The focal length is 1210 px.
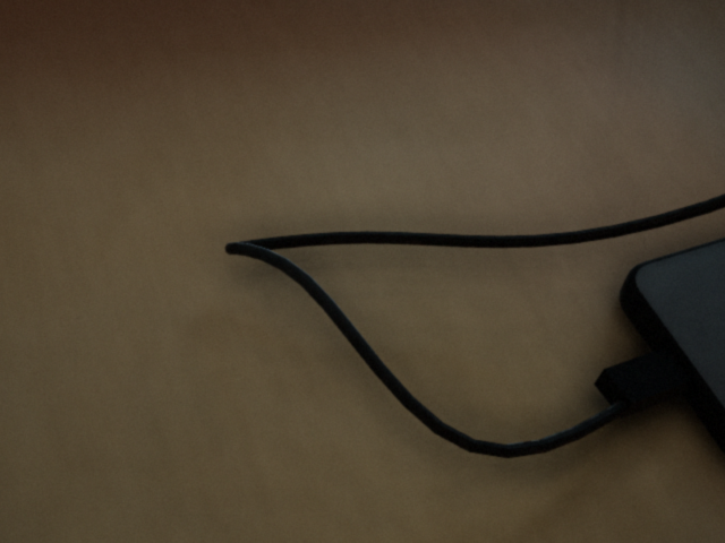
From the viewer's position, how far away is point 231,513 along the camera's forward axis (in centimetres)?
26.9

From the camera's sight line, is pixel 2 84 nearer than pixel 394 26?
Yes

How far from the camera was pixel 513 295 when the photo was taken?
1.050ft

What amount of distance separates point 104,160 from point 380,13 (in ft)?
0.35

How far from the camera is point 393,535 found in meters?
0.27

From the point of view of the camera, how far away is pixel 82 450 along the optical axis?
10.79 inches

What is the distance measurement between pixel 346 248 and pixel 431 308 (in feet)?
0.09

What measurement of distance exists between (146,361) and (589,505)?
0.11 meters

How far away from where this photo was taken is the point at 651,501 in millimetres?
286

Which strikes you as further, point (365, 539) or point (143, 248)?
point (143, 248)

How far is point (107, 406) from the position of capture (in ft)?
0.93

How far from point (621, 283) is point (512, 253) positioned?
3.0 centimetres

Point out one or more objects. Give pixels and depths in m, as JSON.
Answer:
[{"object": "black cable", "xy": [638, 387], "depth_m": 0.293}]

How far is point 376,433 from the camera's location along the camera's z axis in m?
0.29

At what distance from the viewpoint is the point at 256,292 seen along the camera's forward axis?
12.18 inches

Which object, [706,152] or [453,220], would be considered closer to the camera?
[453,220]

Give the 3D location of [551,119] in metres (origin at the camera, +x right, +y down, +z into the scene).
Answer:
(0.057, -0.046, 0.366)

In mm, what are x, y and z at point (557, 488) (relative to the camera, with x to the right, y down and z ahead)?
(46, 51, 285)
